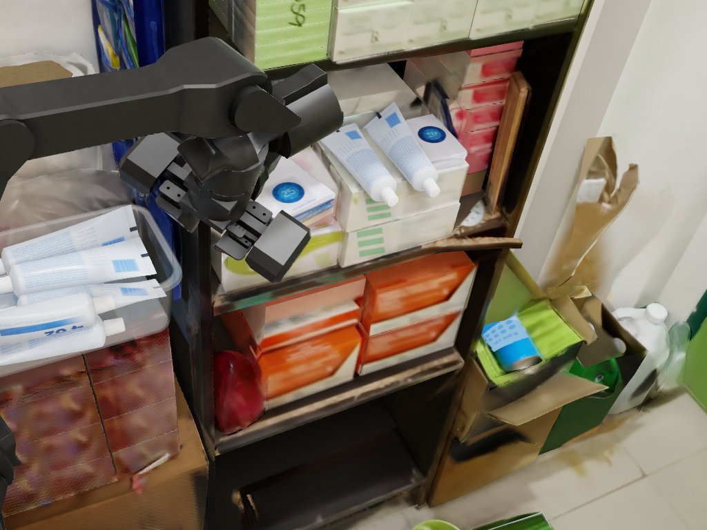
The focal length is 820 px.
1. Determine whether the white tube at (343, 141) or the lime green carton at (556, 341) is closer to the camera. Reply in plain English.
Comparing the white tube at (343, 141) with the lime green carton at (556, 341), the nearer to the camera is the white tube.
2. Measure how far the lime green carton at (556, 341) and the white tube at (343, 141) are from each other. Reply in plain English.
The distance separating the lime green carton at (556, 341) and the white tube at (343, 141) is roughly 0.69 m.
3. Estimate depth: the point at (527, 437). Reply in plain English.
From where the picture was taken, the point at (527, 437) is about 1.84 m away.
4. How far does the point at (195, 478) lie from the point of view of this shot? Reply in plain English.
The point at (195, 478) sits 1.16 m from the camera.
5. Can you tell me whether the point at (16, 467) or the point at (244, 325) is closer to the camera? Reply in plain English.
For the point at (16, 467) versus the point at (244, 325), closer to the camera is the point at (16, 467).
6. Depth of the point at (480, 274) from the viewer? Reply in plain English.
From the viewpoint of this photo, the point at (480, 274) is 1.36 m away.
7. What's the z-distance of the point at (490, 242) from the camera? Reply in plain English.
The point at (490, 242) sits 1.22 m from the camera.
